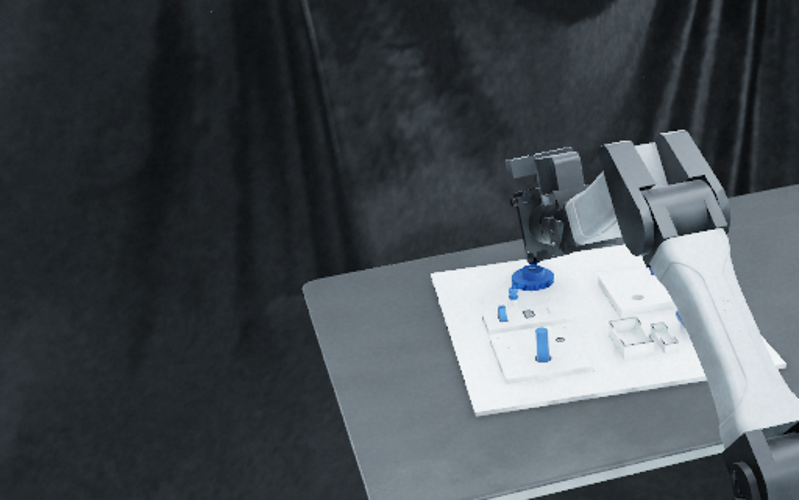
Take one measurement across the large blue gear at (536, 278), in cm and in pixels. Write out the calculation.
Actual size ≈ 6.1 cm
Endpoints: (511, 278), (553, 278)
Apparent size = 553 − 511 = 42 px
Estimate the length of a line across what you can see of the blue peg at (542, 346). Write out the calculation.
Actual size ≈ 4.6 cm
Endpoints: (542, 326), (542, 362)
Apparent size = 362 − 326 = 36 px
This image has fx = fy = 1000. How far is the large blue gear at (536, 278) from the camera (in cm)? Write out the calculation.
Distance = focal length × actual size ÷ apparent size = 1000 × 6.1 ÷ 42 = 145.2 cm
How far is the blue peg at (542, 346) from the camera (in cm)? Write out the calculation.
Distance = focal length × actual size ÷ apparent size = 1000 × 4.6 ÷ 36 = 127.8 cm
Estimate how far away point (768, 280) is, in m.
1.411
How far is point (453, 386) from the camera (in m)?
1.253
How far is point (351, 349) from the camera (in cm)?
136.5
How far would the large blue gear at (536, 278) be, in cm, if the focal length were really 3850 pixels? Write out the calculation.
Distance = focal length × actual size ÷ apparent size = 3850 × 6.1 ÷ 42 = 559.2 cm
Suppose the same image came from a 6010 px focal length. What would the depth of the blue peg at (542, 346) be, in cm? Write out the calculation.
Distance = focal length × actual size ÷ apparent size = 6010 × 4.6 ÷ 36 = 767.9 cm
